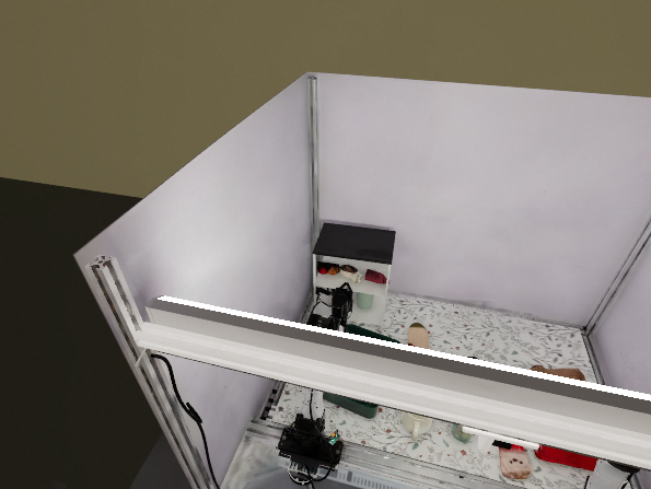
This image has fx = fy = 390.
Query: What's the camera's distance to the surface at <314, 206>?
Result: 1.64 m.
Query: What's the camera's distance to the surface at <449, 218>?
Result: 1.54 m.
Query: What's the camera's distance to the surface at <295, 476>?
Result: 1.21 m.
